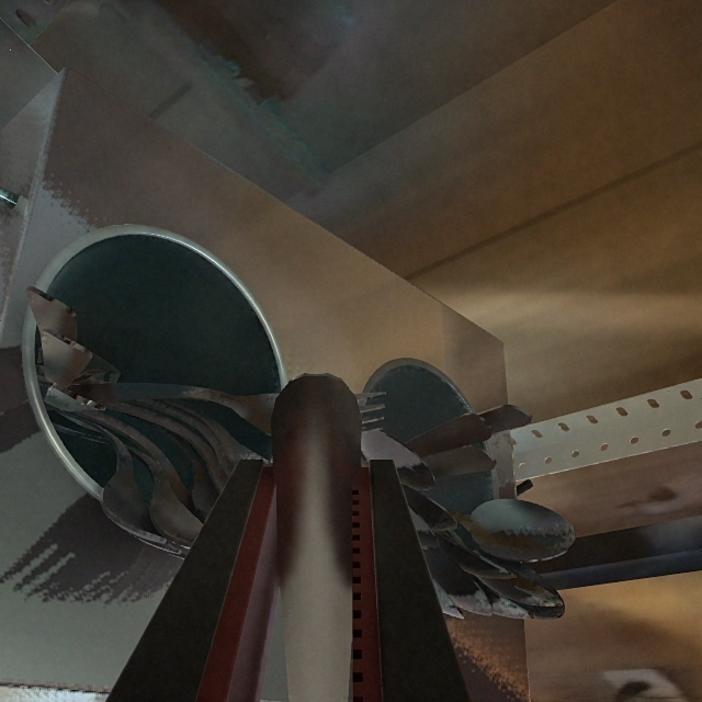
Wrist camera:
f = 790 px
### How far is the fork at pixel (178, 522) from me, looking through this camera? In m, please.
0.271 meters

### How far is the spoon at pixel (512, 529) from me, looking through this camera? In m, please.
0.434 meters

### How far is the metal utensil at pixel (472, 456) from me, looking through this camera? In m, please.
0.349 meters

